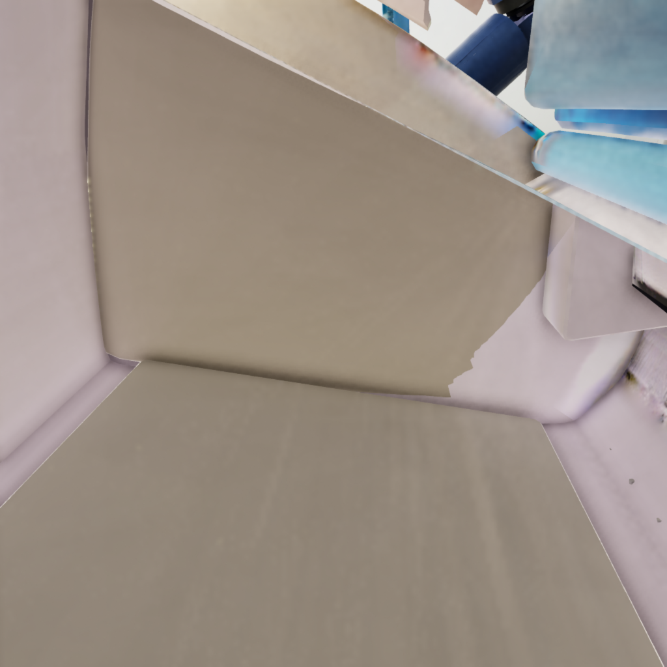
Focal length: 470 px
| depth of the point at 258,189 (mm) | 298 |
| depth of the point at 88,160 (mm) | 298 |
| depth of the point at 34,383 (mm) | 278 |
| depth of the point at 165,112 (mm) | 281 |
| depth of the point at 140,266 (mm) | 324 |
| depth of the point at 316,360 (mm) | 348 |
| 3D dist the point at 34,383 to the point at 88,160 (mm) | 143 |
